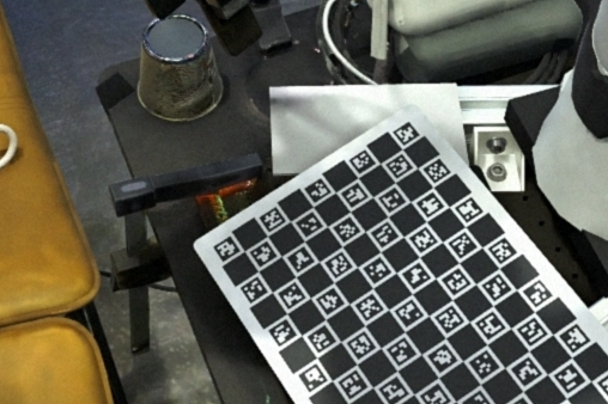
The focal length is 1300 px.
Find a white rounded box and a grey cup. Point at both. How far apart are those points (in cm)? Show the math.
White rounded box: pixel (472, 0), depth ~ 106.1 cm
Grey cup: pixel (171, 75), depth ~ 103.7 cm
Offset across the image ~ 25.1 cm
Depth offset = 106.1 - 103.7 = 2.4 cm
Distance = sqrt(offset across the image**2 + depth offset**2) = sqrt(25.1**2 + 2.4**2) = 25.2 cm
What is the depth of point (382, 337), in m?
0.89
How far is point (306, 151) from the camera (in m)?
0.99
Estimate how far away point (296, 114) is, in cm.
101.8
